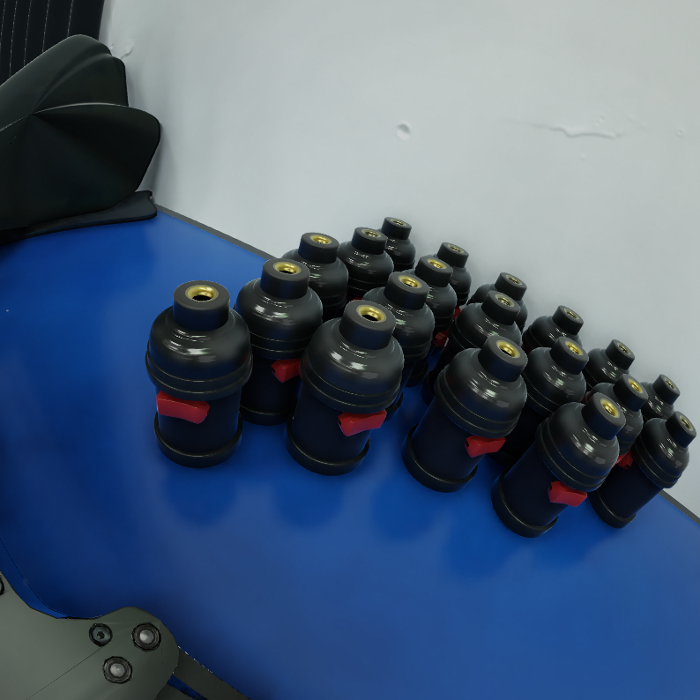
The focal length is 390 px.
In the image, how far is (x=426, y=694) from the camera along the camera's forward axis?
9.9 cm

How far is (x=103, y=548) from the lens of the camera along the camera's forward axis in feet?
0.359

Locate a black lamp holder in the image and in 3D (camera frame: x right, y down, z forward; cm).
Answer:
(336,428), at (-0.5, 3.1, 15.2)

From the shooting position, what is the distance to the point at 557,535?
6.76 inches

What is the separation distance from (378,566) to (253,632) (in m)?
0.056

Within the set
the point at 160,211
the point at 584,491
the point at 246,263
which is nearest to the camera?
the point at 584,491

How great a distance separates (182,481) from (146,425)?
0.035 m

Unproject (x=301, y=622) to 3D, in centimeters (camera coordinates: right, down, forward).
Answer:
(-1.5, 9.4, 11.3)

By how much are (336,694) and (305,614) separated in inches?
1.25

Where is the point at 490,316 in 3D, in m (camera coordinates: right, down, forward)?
(0.072, -0.017, 0.192)

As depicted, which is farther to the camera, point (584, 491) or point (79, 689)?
point (584, 491)

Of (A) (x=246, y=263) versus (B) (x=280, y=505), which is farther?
(A) (x=246, y=263)

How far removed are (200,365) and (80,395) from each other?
94mm

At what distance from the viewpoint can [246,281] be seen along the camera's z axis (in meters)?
0.284

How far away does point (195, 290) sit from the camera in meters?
0.126

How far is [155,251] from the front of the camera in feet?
0.953

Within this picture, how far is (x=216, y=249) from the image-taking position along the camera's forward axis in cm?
31.6

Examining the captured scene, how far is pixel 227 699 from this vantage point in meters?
0.058
